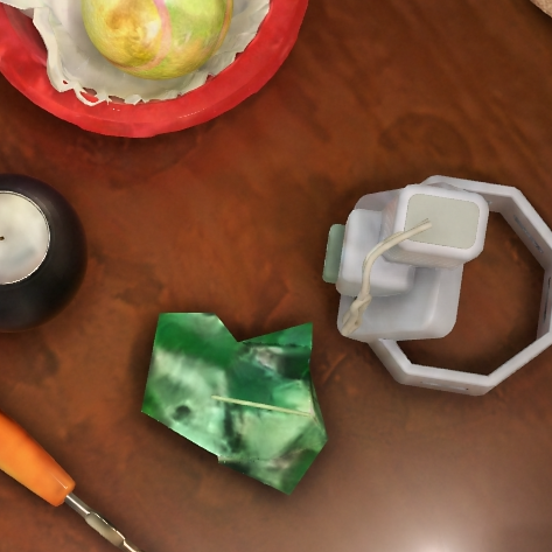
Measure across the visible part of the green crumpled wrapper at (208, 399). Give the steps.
Actual span ≈ 7.5 cm
Opposite edges: (144, 393), (320, 410)
Apparent span = √((320 - 144)² + (410 - 393)²) = 177 px
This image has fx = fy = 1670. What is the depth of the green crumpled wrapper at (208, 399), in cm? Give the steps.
Distance from the camera = focal length × actual span / apparent span = 1670 × 7.5 / 177 = 70.8 cm
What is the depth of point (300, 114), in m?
0.755
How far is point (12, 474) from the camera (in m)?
0.713
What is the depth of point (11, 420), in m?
0.716
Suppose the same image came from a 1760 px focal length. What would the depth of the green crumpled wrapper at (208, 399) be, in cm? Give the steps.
Distance from the camera = focal length × actual span / apparent span = 1760 × 7.5 / 177 = 74.6 cm
